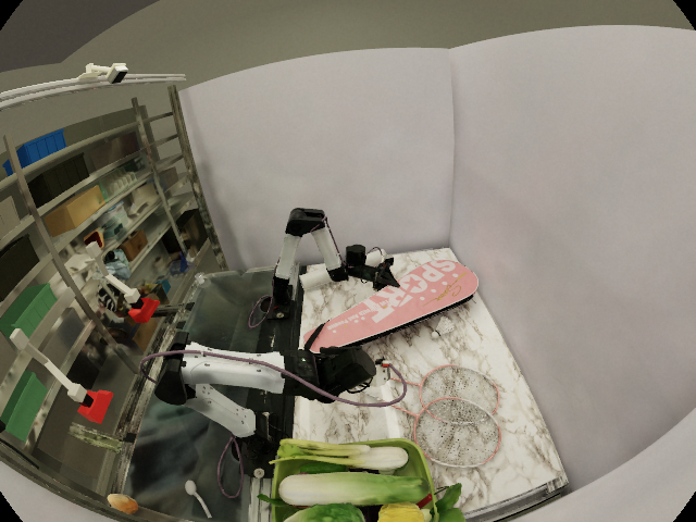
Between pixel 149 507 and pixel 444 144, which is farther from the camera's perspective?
pixel 444 144

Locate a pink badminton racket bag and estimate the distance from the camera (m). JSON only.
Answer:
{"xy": [425, 299], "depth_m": 0.936}

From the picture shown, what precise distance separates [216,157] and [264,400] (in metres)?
0.993

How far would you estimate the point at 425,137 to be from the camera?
110.3cm

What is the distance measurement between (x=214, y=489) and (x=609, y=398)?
972 mm

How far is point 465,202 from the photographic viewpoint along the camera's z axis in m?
1.100

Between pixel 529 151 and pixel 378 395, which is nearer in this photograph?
pixel 529 151

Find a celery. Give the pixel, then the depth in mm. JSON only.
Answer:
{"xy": [289, 446], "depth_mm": 579}

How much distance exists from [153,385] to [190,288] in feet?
1.972

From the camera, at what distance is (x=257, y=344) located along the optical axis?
3.249ft

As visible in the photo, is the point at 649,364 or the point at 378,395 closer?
the point at 649,364

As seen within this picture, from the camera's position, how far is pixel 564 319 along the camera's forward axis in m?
0.544

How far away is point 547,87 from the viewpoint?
0.460 m

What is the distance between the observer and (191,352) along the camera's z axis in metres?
0.414

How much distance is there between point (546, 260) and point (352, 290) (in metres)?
0.760

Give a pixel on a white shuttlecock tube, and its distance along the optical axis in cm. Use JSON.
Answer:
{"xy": [306, 283], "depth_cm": 118.4}

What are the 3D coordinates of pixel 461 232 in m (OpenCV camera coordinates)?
(0.498, -0.126, 1.190)

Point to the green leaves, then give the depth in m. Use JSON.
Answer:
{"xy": [445, 513], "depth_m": 0.407}

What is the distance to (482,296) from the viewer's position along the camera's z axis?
1.039m

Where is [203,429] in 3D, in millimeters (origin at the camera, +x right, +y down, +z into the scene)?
(-445, 519, 705)

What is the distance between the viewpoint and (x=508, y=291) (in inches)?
32.78
